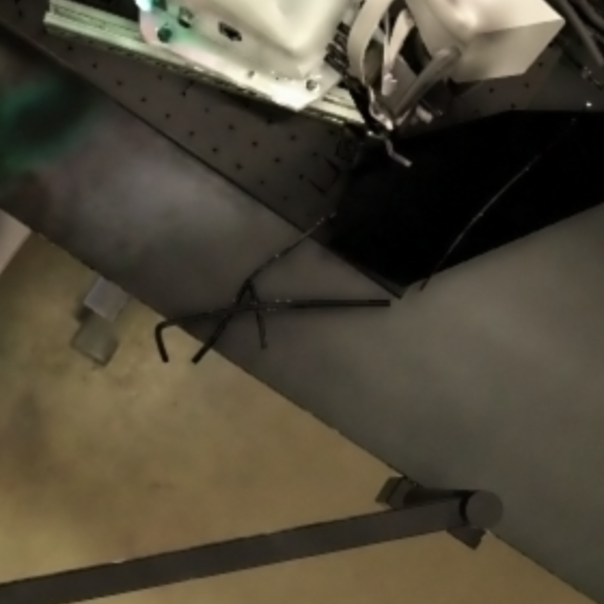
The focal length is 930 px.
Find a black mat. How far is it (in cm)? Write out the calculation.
Location: (378, 190)
Endpoints: (468, 120), (518, 238)
Apparent size = √((518 - 468)² + (238 - 120)²) = 128 px
True size ≈ 12.0 cm
Depth = focal length · true size / apparent size = 930 · 12.0 / 128 = 87.2 cm
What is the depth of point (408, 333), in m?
0.877
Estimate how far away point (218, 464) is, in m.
1.794
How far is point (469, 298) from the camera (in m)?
0.888
